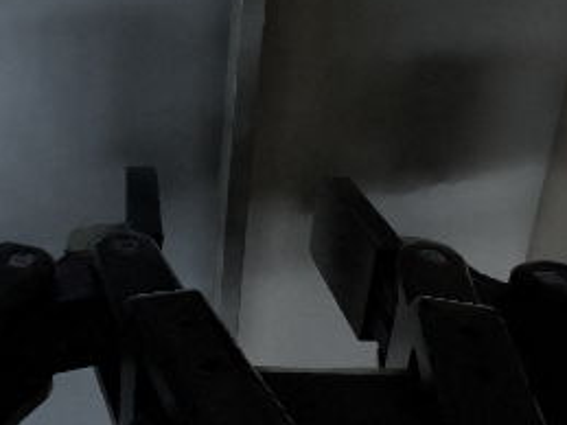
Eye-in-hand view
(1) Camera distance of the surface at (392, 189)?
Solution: 19.8 centimetres
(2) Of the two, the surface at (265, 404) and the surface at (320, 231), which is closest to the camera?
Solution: the surface at (265, 404)
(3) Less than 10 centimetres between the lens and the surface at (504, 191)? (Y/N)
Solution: N
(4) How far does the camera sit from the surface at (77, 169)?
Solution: 17.8 centimetres
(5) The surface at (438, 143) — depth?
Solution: 19.5 centimetres
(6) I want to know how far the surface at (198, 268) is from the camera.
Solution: 19.8 centimetres
